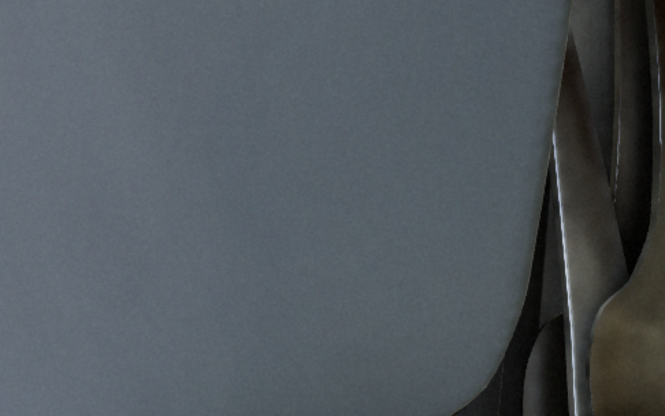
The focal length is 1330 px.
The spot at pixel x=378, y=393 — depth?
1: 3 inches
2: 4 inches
2
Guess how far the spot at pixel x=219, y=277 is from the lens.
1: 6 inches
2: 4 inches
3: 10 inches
2
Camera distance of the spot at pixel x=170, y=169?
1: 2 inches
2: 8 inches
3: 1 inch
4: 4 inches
4
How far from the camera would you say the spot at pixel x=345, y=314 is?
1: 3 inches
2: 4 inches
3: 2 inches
2
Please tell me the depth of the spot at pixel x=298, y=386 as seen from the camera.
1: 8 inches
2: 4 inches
2
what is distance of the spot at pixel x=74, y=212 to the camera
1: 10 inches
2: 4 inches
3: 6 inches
2
